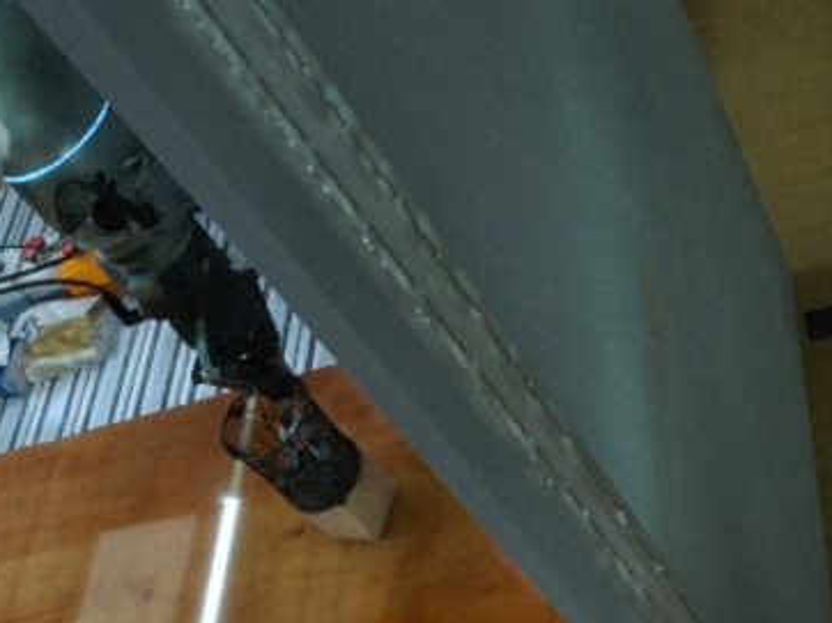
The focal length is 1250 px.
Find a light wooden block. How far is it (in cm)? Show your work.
Position in the image: (336, 522)
Edges: (334, 537), (387, 476)
Size in the image = sqrt((387 - 334)^2 + (537 - 476)^2) = 81 px
Physical size ≈ 7.8 cm
Depth = focal length * physical size / size in the image = 1250 * 7.8 / 81 = 120.4 cm
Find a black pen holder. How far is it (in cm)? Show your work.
Position in the image: (332, 477)
Edges: (262, 476), (325, 413)
Size in the image = sqrt((325 - 262)^2 + (476 - 413)^2) = 89 px
Physical size ≈ 7.8 cm
Depth = focal length * physical size / size in the image = 1250 * 7.8 / 89 = 109.6 cm
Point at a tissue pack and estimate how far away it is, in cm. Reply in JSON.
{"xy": [56, 341], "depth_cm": 158.0}
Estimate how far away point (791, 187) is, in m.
2.153
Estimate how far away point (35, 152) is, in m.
0.857
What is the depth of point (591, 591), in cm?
83.2
